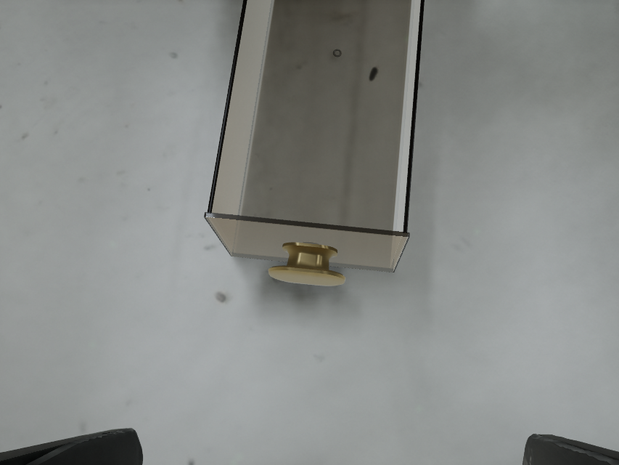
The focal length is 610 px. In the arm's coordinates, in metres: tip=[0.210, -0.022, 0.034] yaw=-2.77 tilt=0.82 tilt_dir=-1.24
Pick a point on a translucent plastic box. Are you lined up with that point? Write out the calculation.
Translucent plastic box: pixel (310, 160)
Where the gripper would land if lowered straight down: (333, 413)
Error right in the image ≈ -0.013 m
Error up in the image ≈ 0.118 m
Image right, in the arm's axes = (cos(yaw), sin(yaw)) = (cos(-2.77), sin(-2.77)) = (-0.932, -0.363)
Image up, in the arm's axes = (-sin(yaw), cos(yaw)) = (0.363, -0.932)
Move = error right × image right + error up × image up = -0.013 × (-0.932, -0.363) + 0.118 × (0.363, -0.932) = (0.055, -0.105) m
Target = tip + move = (0.210, -0.022) + (0.055, -0.105) = (0.265, -0.127) m
Distance to move = √(0.055² + (-0.105)²) = 0.119 m
Lined up (within 0.02 m)? 0.119 ≥ 0.02, so no
